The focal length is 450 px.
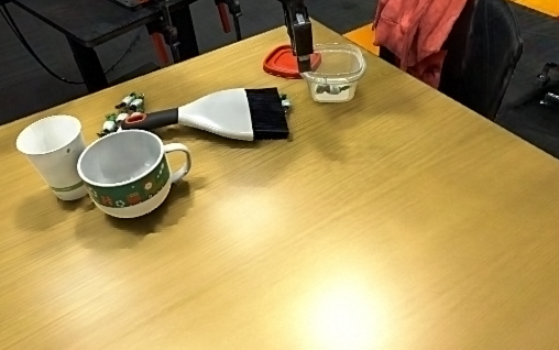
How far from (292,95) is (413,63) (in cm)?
42.0

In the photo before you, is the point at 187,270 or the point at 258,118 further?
the point at 258,118

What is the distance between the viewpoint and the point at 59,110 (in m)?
0.887

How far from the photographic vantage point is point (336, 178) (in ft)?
2.326

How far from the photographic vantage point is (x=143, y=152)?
0.709m

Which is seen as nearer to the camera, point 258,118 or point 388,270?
point 388,270

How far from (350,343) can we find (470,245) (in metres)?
0.216

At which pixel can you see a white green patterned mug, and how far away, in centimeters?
(127, 190), 61.0 centimeters

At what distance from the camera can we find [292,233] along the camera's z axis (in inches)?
25.05

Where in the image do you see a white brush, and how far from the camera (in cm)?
(266, 115), 80.1 cm

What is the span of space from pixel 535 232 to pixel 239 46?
2.328 feet

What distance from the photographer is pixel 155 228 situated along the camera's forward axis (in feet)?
2.160

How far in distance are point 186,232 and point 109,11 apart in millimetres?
697

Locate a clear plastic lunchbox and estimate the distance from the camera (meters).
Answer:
(336, 83), 0.791 meters

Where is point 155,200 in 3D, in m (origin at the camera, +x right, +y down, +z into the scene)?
(-0.176, 0.036, 0.649)

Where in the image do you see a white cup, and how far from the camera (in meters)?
(56, 146), 0.714 meters

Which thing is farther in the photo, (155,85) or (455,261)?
(155,85)

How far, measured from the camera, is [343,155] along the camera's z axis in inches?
29.38

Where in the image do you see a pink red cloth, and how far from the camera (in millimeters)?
(403,10), 1109 millimeters

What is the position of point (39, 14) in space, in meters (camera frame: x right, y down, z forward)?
(-0.583, -0.389, 1.099)

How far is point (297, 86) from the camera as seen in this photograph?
0.901 meters

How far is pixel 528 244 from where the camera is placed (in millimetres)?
600
